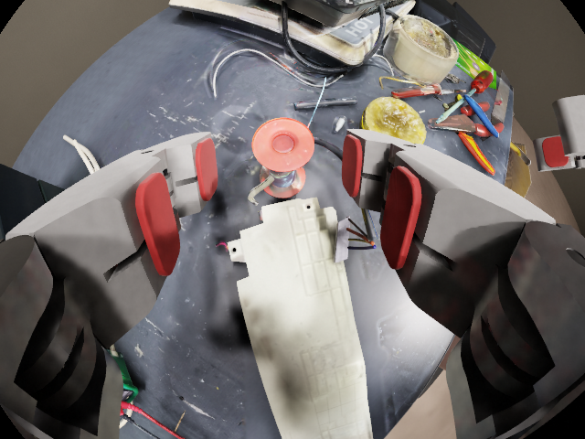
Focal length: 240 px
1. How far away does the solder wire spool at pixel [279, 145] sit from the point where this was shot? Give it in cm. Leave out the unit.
16.4
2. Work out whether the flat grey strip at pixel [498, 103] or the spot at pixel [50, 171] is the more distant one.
flat grey strip at pixel [498, 103]
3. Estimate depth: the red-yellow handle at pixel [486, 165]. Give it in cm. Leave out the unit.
23.5
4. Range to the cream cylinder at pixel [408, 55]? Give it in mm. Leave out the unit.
230
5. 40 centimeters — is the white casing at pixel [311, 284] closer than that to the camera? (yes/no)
yes
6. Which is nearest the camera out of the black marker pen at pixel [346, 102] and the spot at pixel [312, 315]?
spot at pixel [312, 315]
